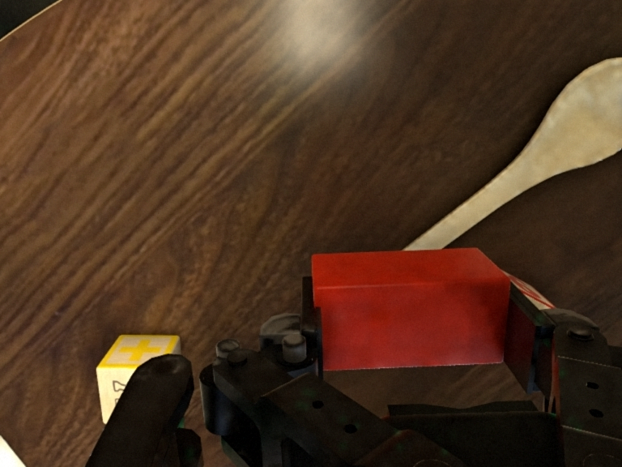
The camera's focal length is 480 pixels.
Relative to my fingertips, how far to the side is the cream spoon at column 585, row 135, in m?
0.09 m to the right
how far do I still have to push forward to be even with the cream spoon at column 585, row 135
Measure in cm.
5 cm
